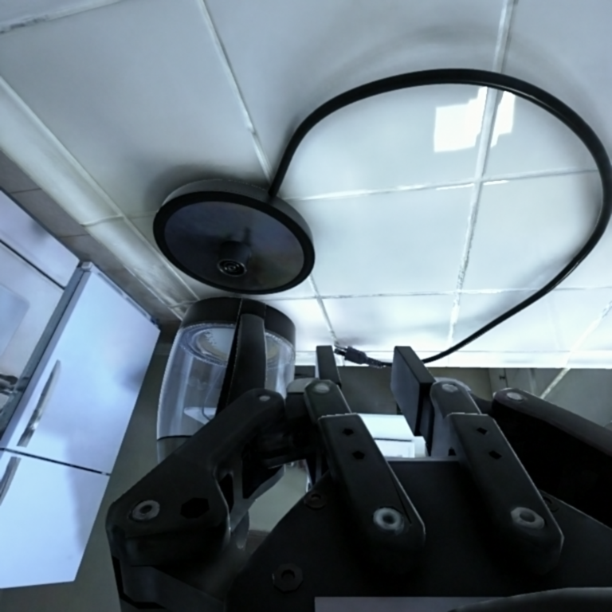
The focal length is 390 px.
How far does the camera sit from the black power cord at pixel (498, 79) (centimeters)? 20.0 centimeters.
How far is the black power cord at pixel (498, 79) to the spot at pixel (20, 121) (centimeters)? 31.8 centimeters.
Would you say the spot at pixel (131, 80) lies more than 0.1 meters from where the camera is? Yes.
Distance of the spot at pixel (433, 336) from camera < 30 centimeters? No.
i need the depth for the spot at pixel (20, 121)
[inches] 11.1 inches.
